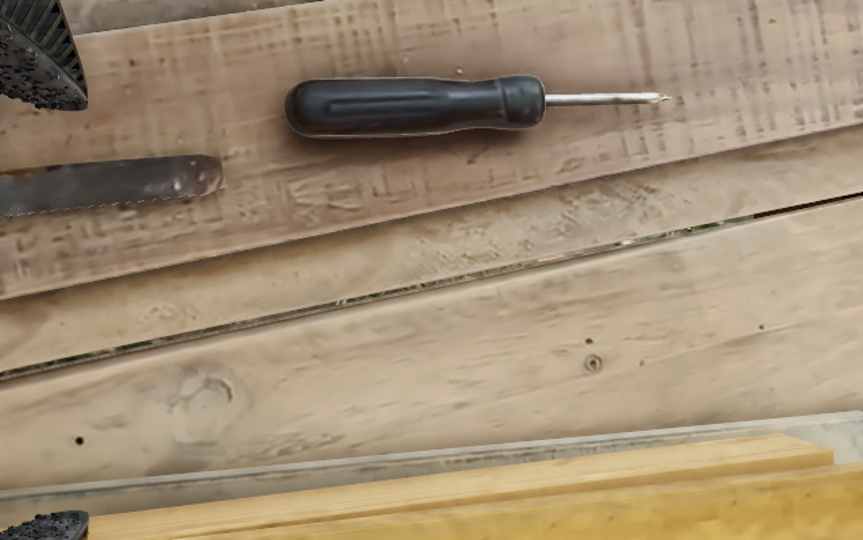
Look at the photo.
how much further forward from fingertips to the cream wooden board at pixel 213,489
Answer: 0.081 metres more.
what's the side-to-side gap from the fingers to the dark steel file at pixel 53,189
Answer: That's 0.046 metres left.
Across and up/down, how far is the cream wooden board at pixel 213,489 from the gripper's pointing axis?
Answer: It's 0.002 metres left and 0.065 metres down.
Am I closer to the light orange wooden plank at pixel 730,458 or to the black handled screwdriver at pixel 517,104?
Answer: The black handled screwdriver, it's closer.
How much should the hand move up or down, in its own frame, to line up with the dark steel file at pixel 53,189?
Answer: Go 0.036 metres up.
